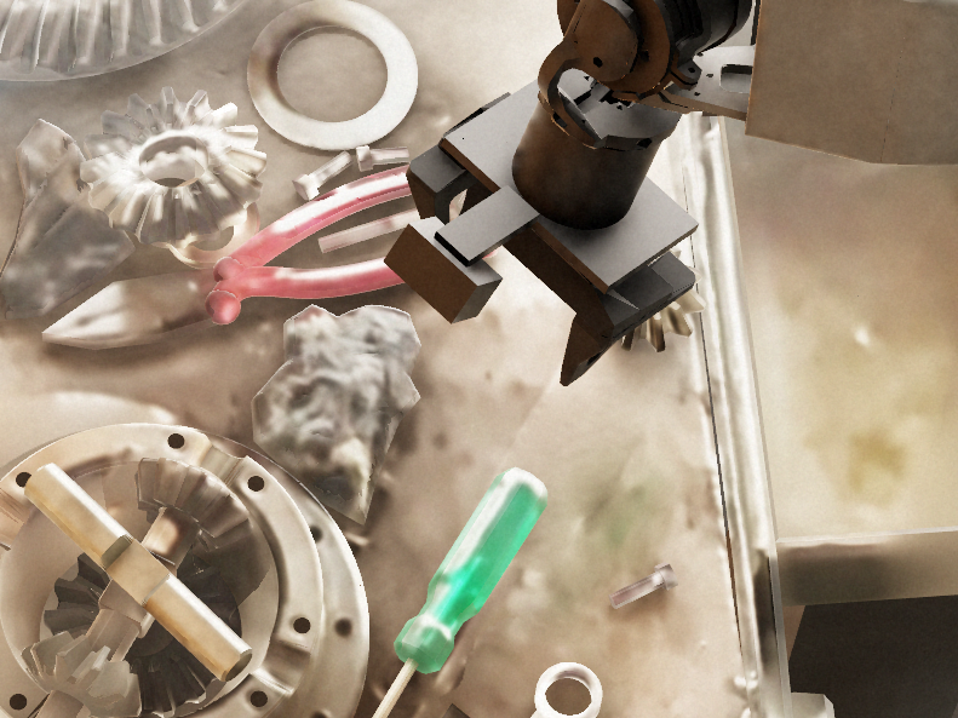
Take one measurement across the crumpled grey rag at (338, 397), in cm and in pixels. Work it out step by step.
Physical size ≈ 6.3 cm
Edges: (277, 371), (398, 424)
Size in pixels = √((398 − 277)² + (424 − 371)²) = 132 px
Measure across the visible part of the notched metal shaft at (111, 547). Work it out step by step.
Physical size ≈ 13.4 cm
Edges: (33, 473), (242, 670)
Size in pixels = √((242 − 33)² + (670 − 473)²) = 287 px
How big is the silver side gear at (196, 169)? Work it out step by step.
Physical size ≈ 8.1 cm
Edges: (89, 158), (257, 176)
Size in pixels = √((257 − 89)² + (176 − 158)²) = 169 px
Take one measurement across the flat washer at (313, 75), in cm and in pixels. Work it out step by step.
Physical size ≈ 8.5 cm
Edges: (247, 75), (417, 75)
Size in pixels = 417 − 247 = 170 px
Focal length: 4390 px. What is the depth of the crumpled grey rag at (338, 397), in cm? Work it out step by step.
Distance from the camera = focal length × physical size / size in pixels = 4390 × 6.3 / 132 = 209.5 cm
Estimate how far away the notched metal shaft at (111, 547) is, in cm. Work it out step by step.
Distance from the camera = focal length × physical size / size in pixels = 4390 × 13.4 / 287 = 205.0 cm
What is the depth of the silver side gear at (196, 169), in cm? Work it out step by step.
Distance from the camera = focal length × physical size / size in pixels = 4390 × 8.1 / 169 = 210.4 cm
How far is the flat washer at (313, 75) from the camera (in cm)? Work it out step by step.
Distance from the camera = focal length × physical size / size in pixels = 4390 × 8.5 / 170 = 219.5 cm
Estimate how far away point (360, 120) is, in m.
2.175
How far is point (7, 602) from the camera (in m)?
2.018
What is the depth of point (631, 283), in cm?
196.7
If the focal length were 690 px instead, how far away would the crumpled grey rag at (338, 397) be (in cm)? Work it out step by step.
Distance from the camera = focal length × physical size / size in pixels = 690 × 6.3 / 132 = 32.9 cm
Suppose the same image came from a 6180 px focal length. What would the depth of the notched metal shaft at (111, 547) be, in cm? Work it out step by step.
Distance from the camera = focal length × physical size / size in pixels = 6180 × 13.4 / 287 = 288.5 cm
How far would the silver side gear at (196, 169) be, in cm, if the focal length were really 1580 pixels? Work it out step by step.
Distance from the camera = focal length × physical size / size in pixels = 1580 × 8.1 / 169 = 75.7 cm
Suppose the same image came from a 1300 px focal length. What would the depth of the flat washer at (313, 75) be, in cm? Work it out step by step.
Distance from the camera = focal length × physical size / size in pixels = 1300 × 8.5 / 170 = 65.0 cm
